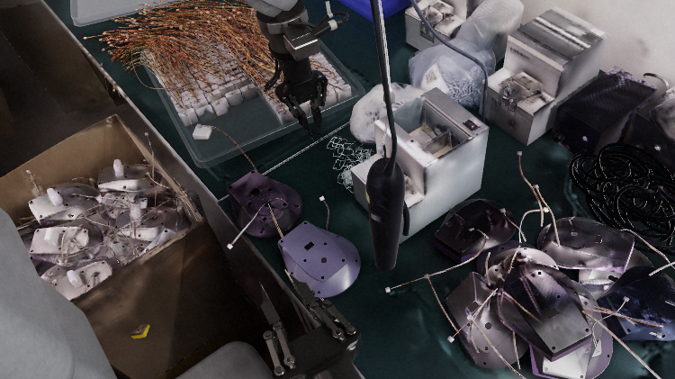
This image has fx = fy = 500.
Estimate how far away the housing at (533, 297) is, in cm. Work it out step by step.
True span ≈ 13.7 cm
Opposite edges: (517, 266), (565, 355)
Apparent span = sqrt((565 - 517)^2 + (355 - 266)^2) = 101 px
Distance = focal length * true span / apparent span = 500 * 13.7 / 101 = 67.8 cm
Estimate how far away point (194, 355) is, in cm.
129.3
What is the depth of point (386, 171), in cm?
57.8
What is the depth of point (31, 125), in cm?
214.9
